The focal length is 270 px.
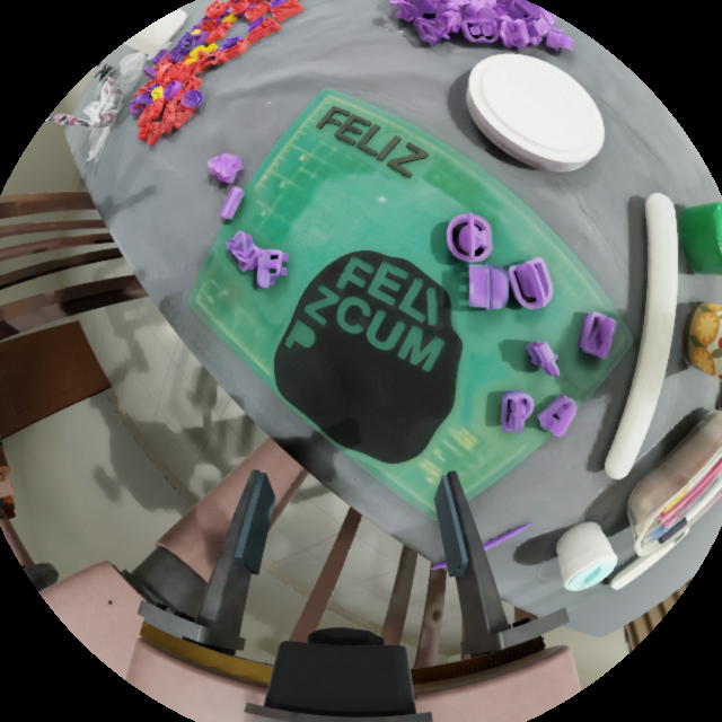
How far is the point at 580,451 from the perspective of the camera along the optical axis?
6.38 inches

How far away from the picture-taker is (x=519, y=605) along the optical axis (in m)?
0.226

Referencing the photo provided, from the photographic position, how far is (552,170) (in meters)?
0.118

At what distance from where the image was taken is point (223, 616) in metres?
0.054

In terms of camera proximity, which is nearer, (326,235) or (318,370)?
(326,235)

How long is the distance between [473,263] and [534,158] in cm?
8.5

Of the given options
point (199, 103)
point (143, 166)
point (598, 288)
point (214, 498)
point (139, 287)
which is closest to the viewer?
point (598, 288)

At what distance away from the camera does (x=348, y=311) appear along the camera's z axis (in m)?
0.178

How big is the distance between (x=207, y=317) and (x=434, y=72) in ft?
0.901

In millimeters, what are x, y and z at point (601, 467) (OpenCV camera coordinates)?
(208, 92, 159)

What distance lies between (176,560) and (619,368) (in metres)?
0.673

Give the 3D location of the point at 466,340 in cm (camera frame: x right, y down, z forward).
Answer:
(6.7, -1.3, 16.4)

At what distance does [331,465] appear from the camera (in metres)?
0.221

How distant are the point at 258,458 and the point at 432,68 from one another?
2.614ft

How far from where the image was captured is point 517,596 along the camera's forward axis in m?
0.221

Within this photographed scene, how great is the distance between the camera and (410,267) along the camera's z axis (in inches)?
6.30

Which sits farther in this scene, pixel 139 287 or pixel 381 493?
pixel 139 287

